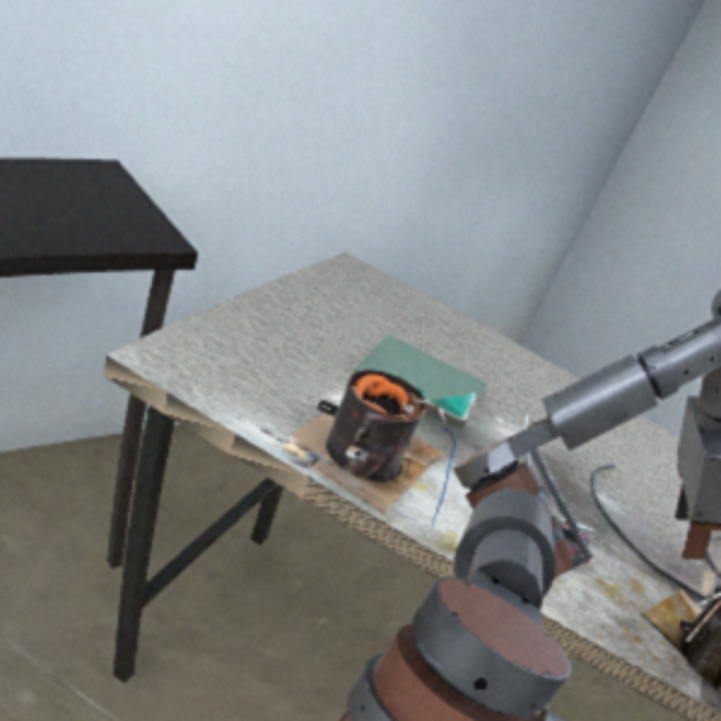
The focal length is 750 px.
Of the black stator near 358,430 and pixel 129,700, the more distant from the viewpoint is pixel 129,700.
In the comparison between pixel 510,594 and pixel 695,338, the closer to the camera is pixel 510,594.
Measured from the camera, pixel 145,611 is 74.5 inches away.
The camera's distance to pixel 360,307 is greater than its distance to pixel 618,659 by 27.5 inches.
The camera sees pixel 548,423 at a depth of 26.9 inches.
